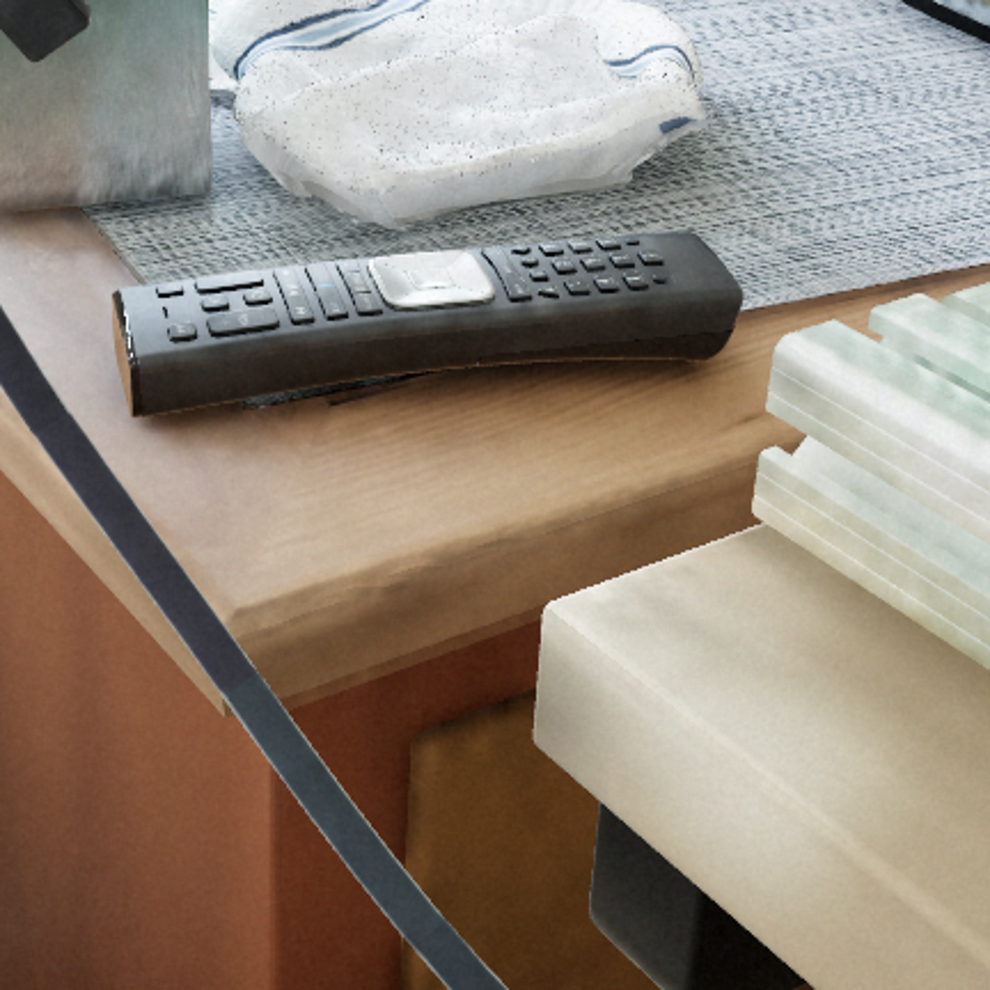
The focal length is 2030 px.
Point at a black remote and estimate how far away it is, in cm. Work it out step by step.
Position in the image: (354, 328)
Endpoints: (115, 355), (724, 265)
Apparent size = √((724 − 115)² + (355 − 265)²) = 616 px
Actual size ≈ 18.9 cm
Depth = focal length × actual size / apparent size = 2030 × 18.9 / 616 = 62.3 cm
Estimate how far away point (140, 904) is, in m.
0.733
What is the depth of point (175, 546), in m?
0.537
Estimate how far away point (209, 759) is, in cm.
63.8
